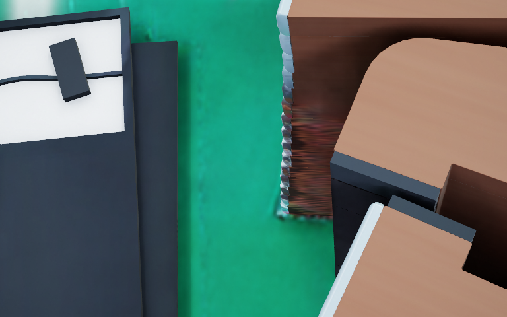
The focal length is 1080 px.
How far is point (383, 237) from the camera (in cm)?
33.9
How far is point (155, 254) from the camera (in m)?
0.567
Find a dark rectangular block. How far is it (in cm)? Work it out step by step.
Position in the image: (66, 72)
Opposite edges: (56, 73), (83, 66)
Size in the image = sqrt((83 - 56)^2 + (73 - 66)^2) = 28 px
Physical size ≈ 1.6 cm
Depth = focal length * physical size / size in the image = 1080 * 1.6 / 28 = 61.7 cm
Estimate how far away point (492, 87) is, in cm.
35.3
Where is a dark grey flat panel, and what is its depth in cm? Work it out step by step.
Position in the image: (151, 88)
Opposite edges: (136, 178), (178, 178)
Size in the image = 178 - 136 = 42 px
Physical size ≈ 2.3 cm
Depth = focal length * physical size / size in the image = 1080 * 2.3 / 42 = 59.1 cm
